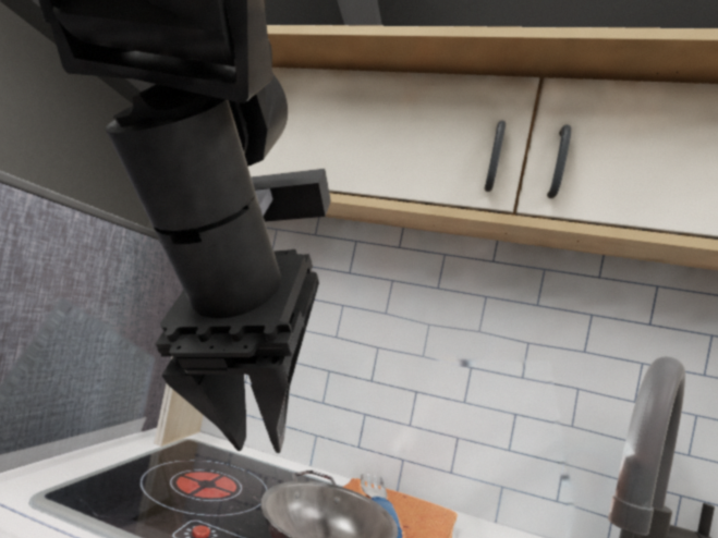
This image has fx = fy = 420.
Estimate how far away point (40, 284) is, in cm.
41.4
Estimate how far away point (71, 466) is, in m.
0.359
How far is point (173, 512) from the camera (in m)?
0.312
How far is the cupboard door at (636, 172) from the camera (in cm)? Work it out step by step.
Real size: about 12.8 cm
Endpoints: (630, 229), (647, 81)
Size in the image = sqrt((647 - 630)^2 + (229 - 81)^2) = 149 px
Depth = focal length * real size / size in the image = 420 * 12.8 / 149 = 36.1 cm
